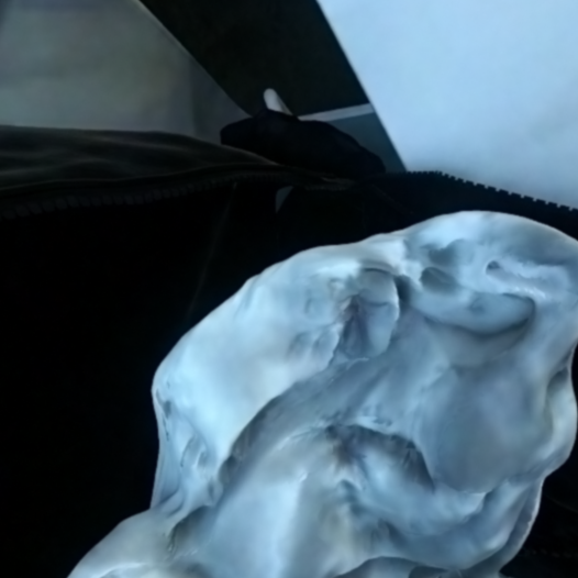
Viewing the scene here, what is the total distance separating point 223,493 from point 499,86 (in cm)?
19.5

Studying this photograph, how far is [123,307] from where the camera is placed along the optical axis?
20.0cm

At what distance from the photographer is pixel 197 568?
8.2cm

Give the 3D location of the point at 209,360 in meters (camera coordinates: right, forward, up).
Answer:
(-0.018, 0.086, -0.017)

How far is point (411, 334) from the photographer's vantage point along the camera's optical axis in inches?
3.72

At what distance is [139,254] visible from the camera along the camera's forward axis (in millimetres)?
197

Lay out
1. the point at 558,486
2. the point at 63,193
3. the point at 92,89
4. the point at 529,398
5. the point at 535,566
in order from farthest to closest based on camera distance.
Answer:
the point at 92,89 > the point at 535,566 > the point at 558,486 > the point at 63,193 > the point at 529,398

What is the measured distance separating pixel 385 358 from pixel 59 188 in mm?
103

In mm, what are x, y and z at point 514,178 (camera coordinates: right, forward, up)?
(105, 179, 50)

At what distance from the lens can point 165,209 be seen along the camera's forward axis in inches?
8.01

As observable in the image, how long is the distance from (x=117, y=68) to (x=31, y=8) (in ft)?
0.187

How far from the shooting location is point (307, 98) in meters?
0.879

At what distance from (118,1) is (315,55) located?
0.727 metres

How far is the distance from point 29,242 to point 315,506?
146 millimetres

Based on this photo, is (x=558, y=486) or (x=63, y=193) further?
(x=558, y=486)

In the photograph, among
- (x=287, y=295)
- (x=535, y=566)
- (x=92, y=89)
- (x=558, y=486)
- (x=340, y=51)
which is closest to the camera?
(x=287, y=295)

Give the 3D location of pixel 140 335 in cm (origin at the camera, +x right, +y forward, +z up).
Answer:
(-8.4, 21.6, -2.8)

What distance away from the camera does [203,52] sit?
3.023 ft

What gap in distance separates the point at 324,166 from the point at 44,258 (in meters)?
0.150

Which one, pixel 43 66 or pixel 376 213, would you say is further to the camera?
pixel 43 66

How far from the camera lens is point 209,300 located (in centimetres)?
31.3

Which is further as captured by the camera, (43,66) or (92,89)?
(92,89)

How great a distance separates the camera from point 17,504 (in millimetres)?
165
